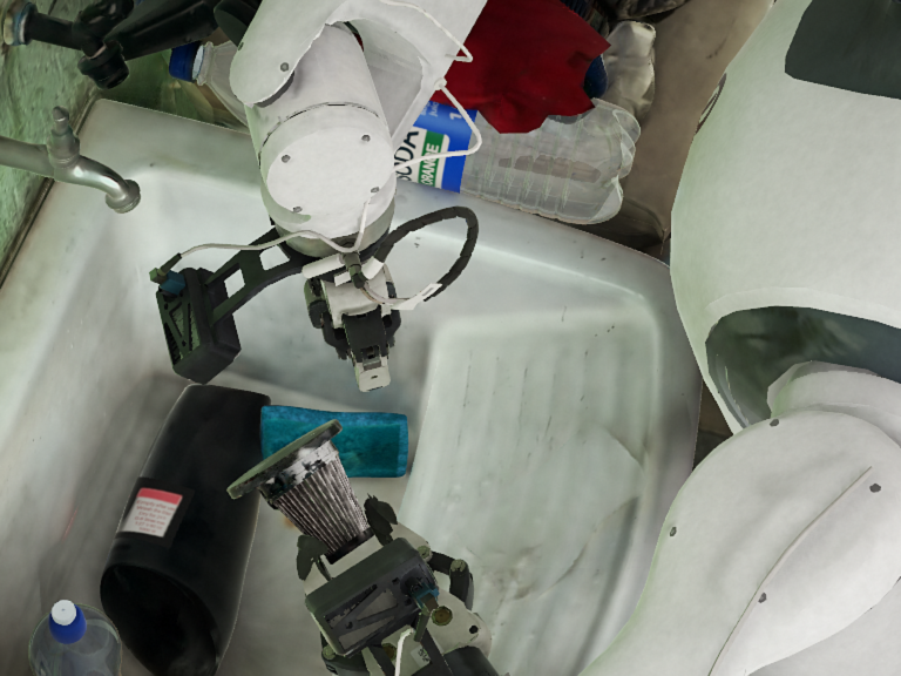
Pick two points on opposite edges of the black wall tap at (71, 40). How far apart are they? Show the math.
Physical size ≈ 8.4 cm
Edge pixels: (8, 9), (128, 68)
Size in pixels = √((128 - 8)² + (68 - 9)²) = 134 px
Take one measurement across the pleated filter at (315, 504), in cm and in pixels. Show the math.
Physical size ≈ 7.5 cm
Edge pixels: (279, 450), (347, 553)
Size in pixels = √((347 - 279)² + (553 - 450)²) = 123 px
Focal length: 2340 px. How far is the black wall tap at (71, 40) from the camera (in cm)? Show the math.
Depth = focal length · physical size / size in pixels = 2340 · 8.4 / 134 = 146.7 cm
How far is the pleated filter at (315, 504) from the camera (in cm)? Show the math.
Depth = focal length · physical size / size in pixels = 2340 · 7.5 / 123 = 142.7 cm
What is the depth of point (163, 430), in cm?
180.2
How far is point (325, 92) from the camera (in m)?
1.309
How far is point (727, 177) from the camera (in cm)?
111.7
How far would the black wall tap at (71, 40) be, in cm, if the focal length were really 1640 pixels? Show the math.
Depth = focal length · physical size / size in pixels = 1640 · 8.4 / 134 = 102.8 cm
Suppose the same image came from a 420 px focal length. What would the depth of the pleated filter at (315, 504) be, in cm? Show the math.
Depth = focal length · physical size / size in pixels = 420 · 7.5 / 123 = 25.6 cm
